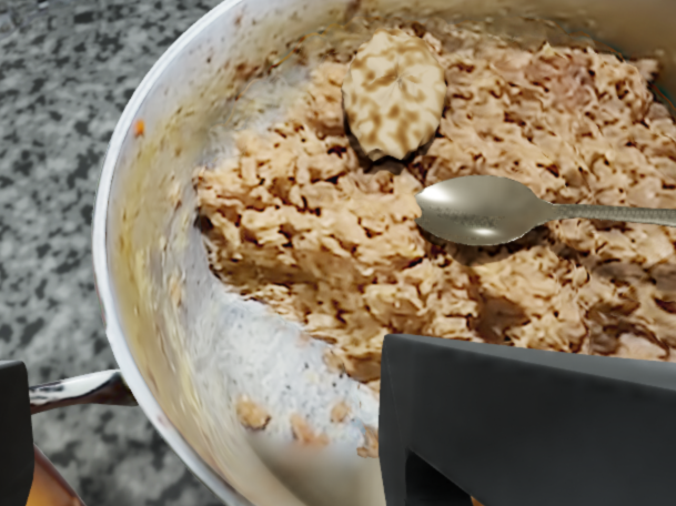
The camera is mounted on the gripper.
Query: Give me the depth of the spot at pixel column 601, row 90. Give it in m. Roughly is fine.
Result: Approx. 0.23m
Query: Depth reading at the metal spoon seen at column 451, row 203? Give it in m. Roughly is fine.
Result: Approx. 0.21m
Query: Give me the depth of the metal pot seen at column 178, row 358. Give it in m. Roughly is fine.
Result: Approx. 0.20m
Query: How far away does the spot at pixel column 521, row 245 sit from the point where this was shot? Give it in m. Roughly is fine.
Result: Approx. 0.21m
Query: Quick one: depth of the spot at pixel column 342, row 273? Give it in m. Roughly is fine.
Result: Approx. 0.22m
